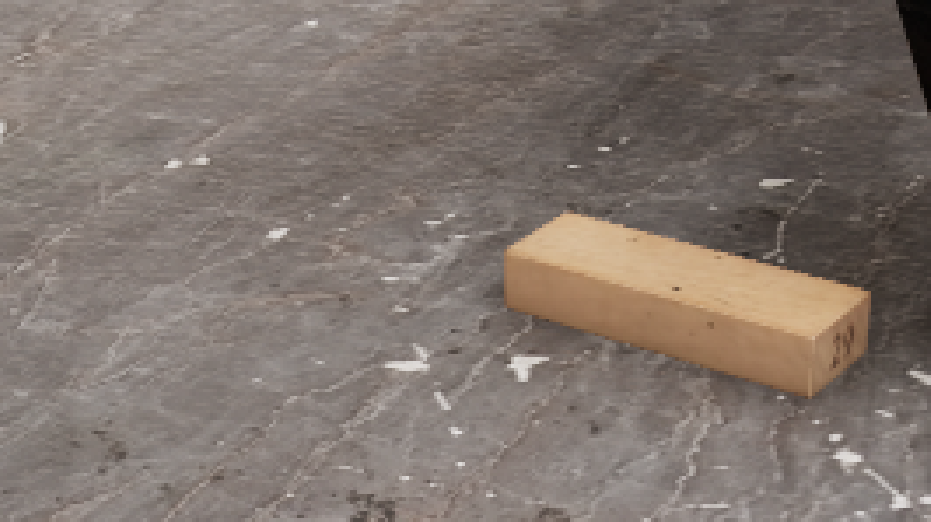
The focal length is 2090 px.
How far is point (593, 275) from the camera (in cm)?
44.4
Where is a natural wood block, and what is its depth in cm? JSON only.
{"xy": [782, 324], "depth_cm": 42.0}
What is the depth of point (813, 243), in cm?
48.4
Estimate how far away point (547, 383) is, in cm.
43.5
